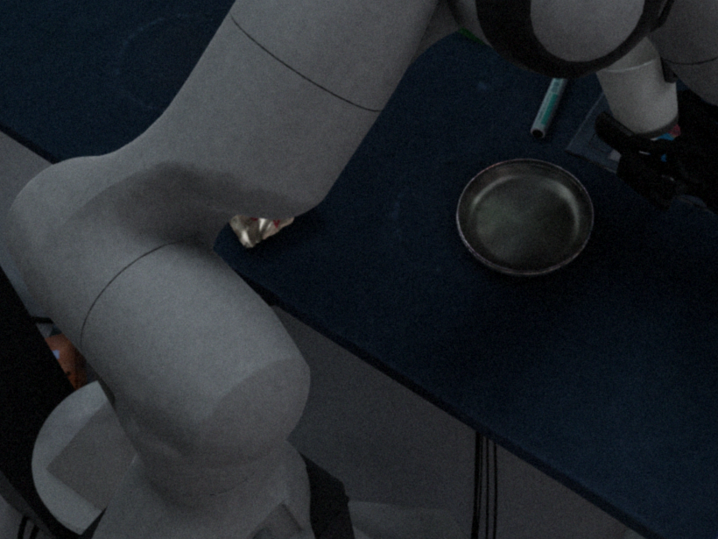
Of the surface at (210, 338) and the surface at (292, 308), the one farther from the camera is the surface at (292, 308).
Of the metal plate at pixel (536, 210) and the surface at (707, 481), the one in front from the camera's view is the surface at (707, 481).
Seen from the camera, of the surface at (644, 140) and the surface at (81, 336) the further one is the surface at (644, 140).
